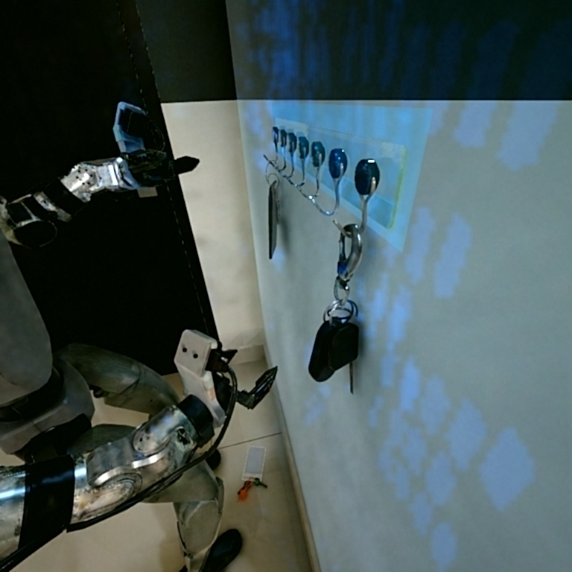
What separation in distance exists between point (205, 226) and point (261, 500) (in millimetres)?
957

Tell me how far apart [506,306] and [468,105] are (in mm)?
69

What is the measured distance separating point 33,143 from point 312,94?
94.6 cm

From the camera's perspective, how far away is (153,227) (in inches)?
38.57

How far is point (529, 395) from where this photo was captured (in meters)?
0.09

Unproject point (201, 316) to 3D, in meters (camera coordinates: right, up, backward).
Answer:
(-0.372, -0.136, -1.228)

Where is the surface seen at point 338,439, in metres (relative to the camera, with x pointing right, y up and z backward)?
(0.062, -0.181, -0.329)

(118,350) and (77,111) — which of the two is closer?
(77,111)

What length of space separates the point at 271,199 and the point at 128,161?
282 mm

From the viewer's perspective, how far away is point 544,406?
0.09 m

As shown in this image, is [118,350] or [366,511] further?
[118,350]

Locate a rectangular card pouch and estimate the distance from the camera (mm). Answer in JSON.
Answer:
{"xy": [254, 463], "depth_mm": 1020}

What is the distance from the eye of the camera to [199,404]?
0.35 m

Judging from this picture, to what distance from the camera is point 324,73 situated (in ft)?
0.67

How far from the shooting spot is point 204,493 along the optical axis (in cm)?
60.3

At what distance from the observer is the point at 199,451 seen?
106.5 cm

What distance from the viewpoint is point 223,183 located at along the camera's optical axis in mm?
950

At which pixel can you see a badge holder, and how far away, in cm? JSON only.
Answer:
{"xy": [271, 222], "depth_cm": 40.4}
